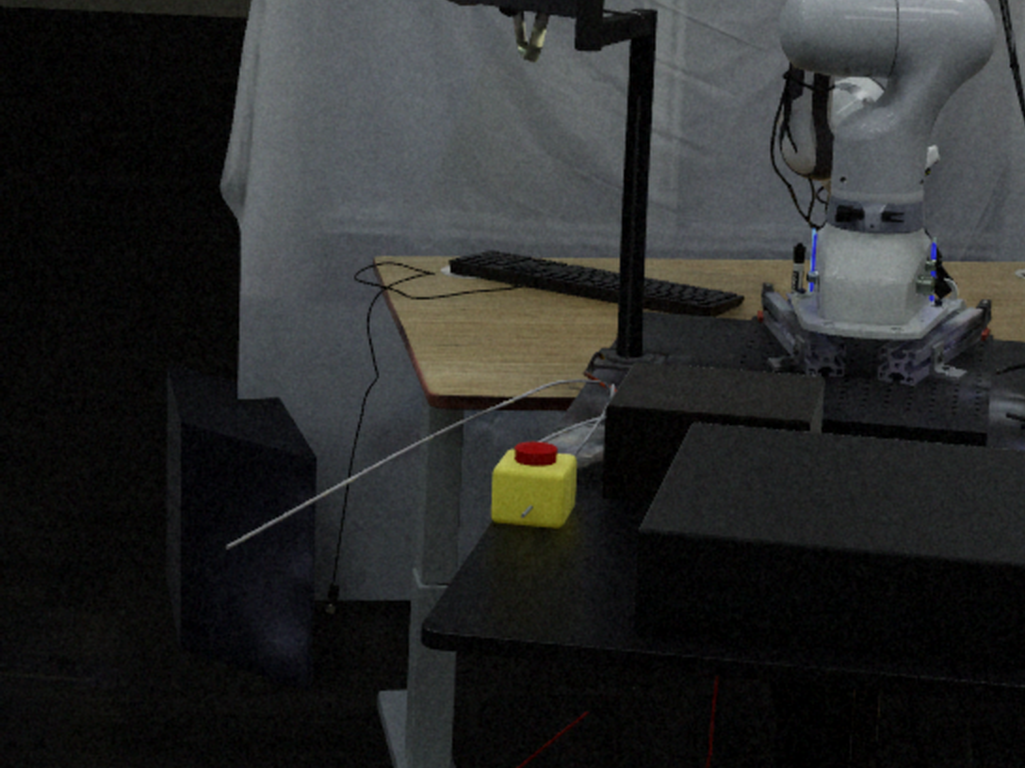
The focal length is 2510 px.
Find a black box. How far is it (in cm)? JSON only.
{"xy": [843, 576], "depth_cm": 206.6}
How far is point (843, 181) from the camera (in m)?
2.95
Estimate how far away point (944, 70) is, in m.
2.91
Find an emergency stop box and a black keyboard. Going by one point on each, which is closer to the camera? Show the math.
Emergency stop box: pixel (551, 503), depth ≈ 234.3 cm
Black keyboard: pixel (609, 283), depth ≈ 373.8 cm
Depths: 234.3 < 373.8
Answer: emergency stop box
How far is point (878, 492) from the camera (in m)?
2.22
